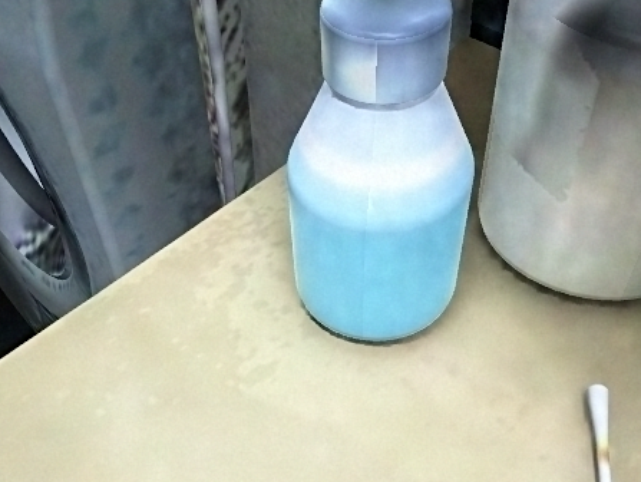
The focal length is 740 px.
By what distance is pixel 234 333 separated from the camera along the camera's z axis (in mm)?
185

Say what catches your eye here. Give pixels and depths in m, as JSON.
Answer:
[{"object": "light blue bottle", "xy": [352, 235], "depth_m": 0.152}]

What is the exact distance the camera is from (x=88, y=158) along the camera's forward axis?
621 mm

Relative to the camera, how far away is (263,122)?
0.52 m

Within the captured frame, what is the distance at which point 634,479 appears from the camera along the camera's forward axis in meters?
0.15

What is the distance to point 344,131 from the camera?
0.14 meters

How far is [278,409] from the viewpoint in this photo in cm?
17.0

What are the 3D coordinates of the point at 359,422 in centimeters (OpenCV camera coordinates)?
(0.9, 4.1, 16.6)

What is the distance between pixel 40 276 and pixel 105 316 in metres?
0.87

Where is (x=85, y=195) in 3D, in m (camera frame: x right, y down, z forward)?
(-0.206, -0.039, 0.651)

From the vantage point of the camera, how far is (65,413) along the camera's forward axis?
0.17 metres

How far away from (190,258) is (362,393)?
6.3 centimetres

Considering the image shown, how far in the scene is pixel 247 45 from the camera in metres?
0.49

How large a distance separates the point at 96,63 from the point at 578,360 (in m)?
0.50

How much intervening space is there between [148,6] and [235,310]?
1.516 feet

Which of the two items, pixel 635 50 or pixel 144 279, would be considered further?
pixel 144 279

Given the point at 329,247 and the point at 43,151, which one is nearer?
the point at 329,247
